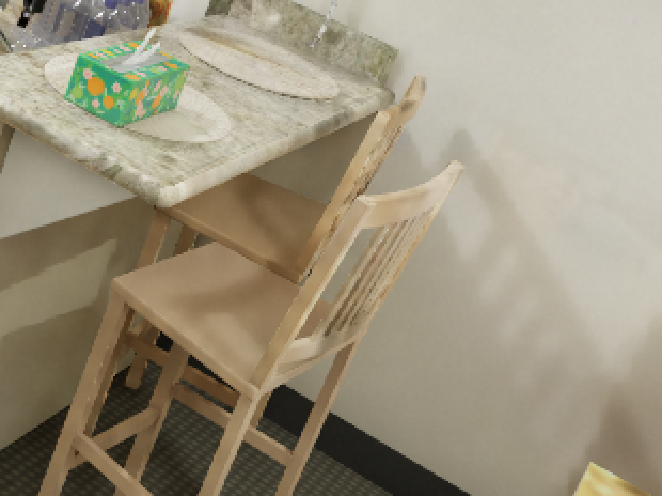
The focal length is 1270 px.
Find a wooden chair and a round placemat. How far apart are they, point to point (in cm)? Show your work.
Wooden chair: pixel (242, 326), depth ≈ 239.6 cm
Round placemat: pixel (272, 71), depth ≈ 292.1 cm
Gap across the image ≈ 49.5 cm
Depth gap = 292.1 - 239.6 = 52.5 cm
Straight-line distance = √(gap across the image² + depth gap²) = √(49.5² + 52.5²) = 72.2 cm
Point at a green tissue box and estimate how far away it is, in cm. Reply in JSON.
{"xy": [154, 93], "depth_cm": 233.0}
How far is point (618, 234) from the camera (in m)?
2.936
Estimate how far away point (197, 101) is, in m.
2.538
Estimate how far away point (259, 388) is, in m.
2.200
